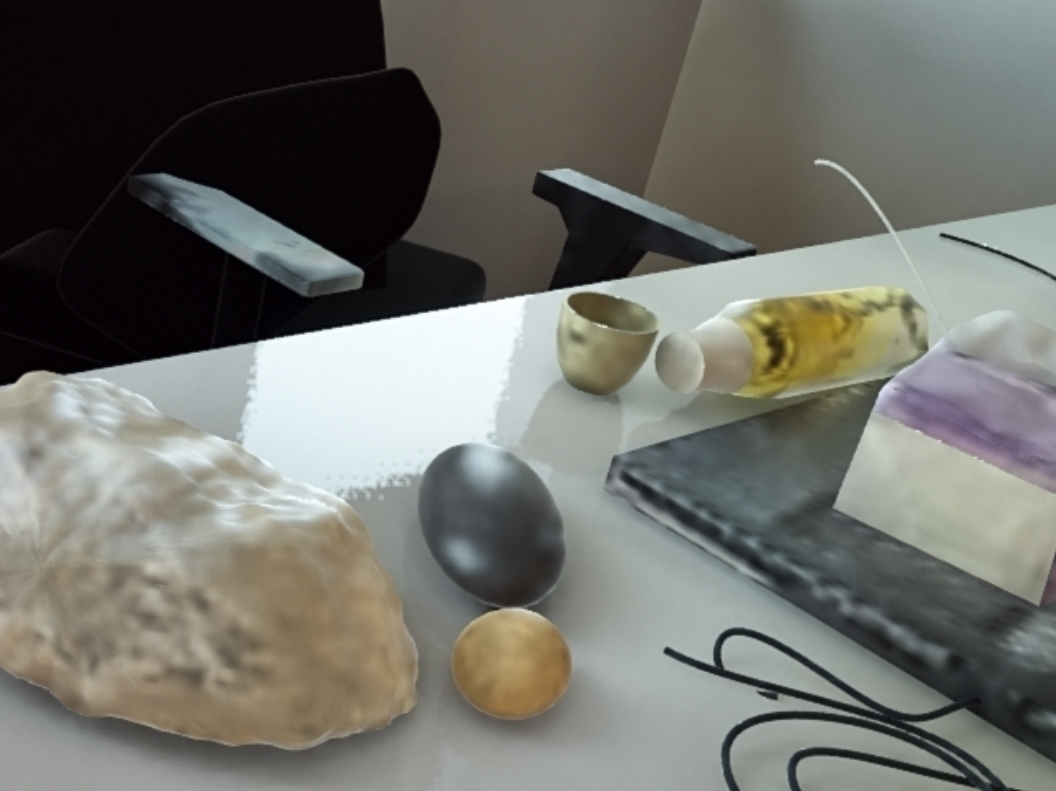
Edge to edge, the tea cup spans 5.1cm.
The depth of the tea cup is 70.7cm.
